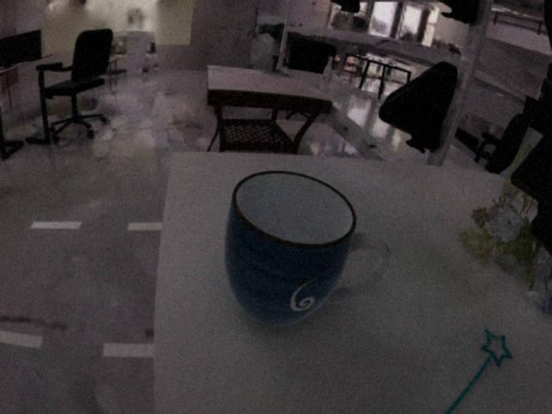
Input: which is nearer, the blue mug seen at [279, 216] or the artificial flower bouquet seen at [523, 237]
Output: the blue mug
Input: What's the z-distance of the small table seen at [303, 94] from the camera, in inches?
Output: roughly 53.2 inches
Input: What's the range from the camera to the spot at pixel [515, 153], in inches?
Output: roughly 48.4 inches
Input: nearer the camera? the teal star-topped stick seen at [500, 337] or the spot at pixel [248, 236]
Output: the spot at pixel [248, 236]
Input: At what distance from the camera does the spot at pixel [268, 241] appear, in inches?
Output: roughly 5.7 inches
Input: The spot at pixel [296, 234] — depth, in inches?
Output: roughly 9.1 inches
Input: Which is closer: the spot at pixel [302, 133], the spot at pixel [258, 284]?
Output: the spot at pixel [258, 284]
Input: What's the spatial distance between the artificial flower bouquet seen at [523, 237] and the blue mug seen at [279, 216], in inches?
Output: roughly 13.9 inches
